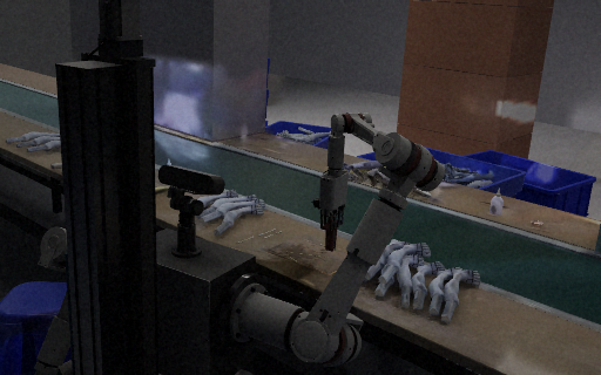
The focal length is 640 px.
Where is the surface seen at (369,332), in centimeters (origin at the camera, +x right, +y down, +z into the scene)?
(25.9, 54.6, 239.9)

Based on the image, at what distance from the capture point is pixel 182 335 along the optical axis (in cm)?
138.3

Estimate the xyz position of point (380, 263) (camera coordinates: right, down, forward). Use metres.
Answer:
(0.194, 0.183, 1.536)

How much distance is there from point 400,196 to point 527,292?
555mm

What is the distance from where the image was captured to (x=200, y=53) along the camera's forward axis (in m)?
2.71

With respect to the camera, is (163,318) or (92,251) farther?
(163,318)

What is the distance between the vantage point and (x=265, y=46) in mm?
2869

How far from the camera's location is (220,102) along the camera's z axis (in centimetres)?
274.8

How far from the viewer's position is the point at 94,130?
1084 millimetres

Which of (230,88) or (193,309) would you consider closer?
(193,309)

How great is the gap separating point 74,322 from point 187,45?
5.785 feet

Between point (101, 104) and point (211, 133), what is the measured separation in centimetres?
167.9

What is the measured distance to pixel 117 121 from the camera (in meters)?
1.13

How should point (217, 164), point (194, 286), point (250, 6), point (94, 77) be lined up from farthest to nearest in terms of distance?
point (250, 6), point (217, 164), point (194, 286), point (94, 77)

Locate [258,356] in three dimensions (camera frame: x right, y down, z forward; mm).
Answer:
(-143, 583, 2191)

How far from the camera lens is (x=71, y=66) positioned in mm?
1066

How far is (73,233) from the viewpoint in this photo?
3.850 ft

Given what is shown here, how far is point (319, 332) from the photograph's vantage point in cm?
119.8

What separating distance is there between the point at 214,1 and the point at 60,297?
4.306 ft

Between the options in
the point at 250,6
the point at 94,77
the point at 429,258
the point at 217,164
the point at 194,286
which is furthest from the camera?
the point at 250,6

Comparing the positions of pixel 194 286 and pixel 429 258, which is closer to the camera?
pixel 194 286

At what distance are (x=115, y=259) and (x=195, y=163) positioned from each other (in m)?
1.31

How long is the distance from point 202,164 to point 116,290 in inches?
50.71
